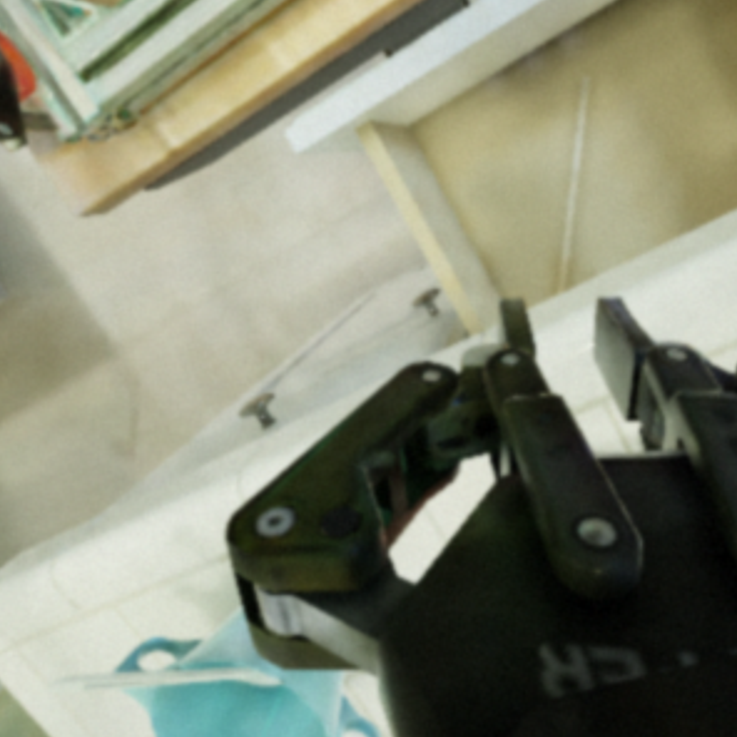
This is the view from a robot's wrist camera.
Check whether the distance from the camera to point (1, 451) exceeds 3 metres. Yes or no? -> No
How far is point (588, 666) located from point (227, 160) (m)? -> 1.3
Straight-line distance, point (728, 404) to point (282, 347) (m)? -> 1.3
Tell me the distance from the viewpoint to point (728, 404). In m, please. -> 0.1
